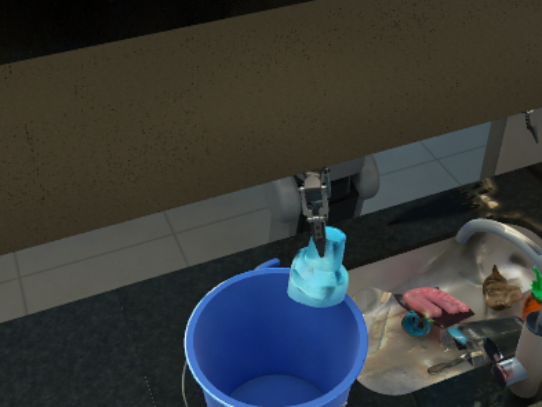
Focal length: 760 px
1. what is distance of the light blue container @ (309, 275) to the camera
No need to be exact.
about 1.2 metres
2. which is nearer, the pink u-shaped pack @ (437, 305) or the tap spout @ (515, 239)
the tap spout
3. Which is the more distant of the steel tap @ (523, 362) and pixel (144, 276)?
pixel (144, 276)
4. What distance is there between the steel tap @ (523, 362) and the blue bucket @ (283, 389)? No need to be exact.
about 0.4 metres
5. Please identify which of pixel (177, 144) and the blue bucket @ (283, 389) is nearest the camera.
pixel (177, 144)
6. Does pixel (145, 403) or pixel (297, 290) sit farther from the camera?
pixel (145, 403)
